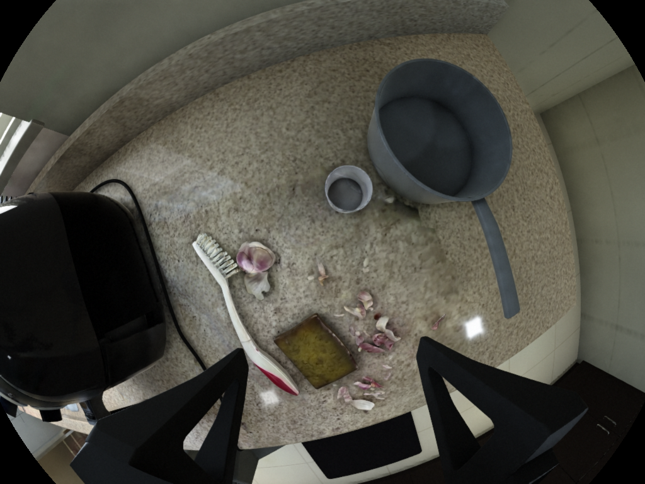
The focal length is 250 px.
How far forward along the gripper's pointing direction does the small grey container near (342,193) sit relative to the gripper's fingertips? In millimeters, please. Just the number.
222
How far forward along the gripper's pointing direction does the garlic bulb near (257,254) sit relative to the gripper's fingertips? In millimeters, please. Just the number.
193
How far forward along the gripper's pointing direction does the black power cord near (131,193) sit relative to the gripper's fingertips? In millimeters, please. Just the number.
227
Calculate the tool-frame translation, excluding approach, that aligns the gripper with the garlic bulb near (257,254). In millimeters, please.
81 left, then 26 down
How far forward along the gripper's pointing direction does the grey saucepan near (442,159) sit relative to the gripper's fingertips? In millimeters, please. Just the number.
233
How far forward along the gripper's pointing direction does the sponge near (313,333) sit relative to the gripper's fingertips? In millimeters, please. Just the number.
158
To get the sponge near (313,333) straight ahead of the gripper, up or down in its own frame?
down
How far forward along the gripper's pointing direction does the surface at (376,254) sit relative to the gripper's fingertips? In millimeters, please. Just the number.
202
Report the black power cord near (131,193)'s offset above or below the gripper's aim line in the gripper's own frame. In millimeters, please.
58 up
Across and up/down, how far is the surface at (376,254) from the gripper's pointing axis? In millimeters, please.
65 right, then 29 down
